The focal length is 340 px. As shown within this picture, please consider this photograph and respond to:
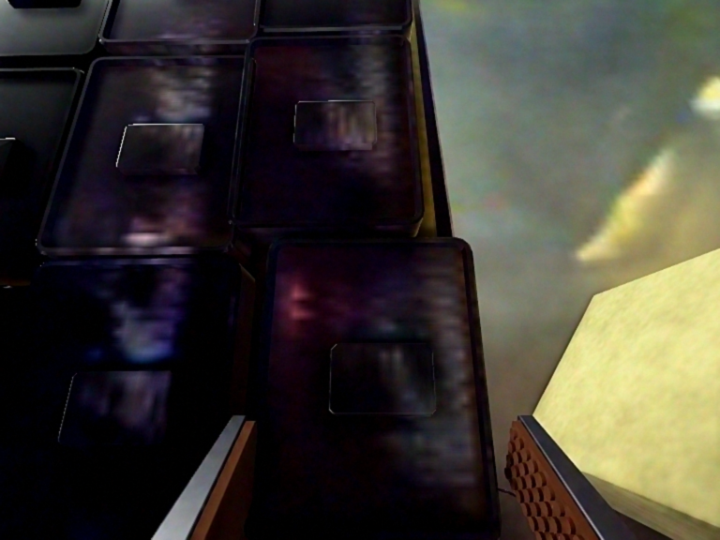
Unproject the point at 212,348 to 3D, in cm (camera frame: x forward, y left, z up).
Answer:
(11.4, 4.9, -2.6)

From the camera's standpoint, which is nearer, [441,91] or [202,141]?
[202,141]

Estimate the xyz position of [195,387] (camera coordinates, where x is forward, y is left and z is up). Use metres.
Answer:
(0.111, 0.053, -0.038)

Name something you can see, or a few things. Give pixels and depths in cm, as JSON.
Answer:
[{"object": "black shell", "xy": [328, 94], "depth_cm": 14.7}]

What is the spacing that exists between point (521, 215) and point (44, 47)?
100.5 cm

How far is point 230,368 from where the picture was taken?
0.361 ft

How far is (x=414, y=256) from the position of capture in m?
0.12

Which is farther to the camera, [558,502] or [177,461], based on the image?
[177,461]

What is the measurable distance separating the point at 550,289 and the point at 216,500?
97.6 centimetres

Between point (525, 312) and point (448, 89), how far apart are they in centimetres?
73.7

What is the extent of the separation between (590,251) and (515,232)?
7.94 inches

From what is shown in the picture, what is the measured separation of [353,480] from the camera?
10.3 centimetres

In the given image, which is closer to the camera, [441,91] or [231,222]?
[231,222]

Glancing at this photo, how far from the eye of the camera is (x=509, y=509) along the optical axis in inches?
29.35

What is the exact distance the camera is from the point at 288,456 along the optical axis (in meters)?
0.10

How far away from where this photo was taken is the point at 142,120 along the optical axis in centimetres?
14.4

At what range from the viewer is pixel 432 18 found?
1202 millimetres

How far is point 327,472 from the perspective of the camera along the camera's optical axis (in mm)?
103
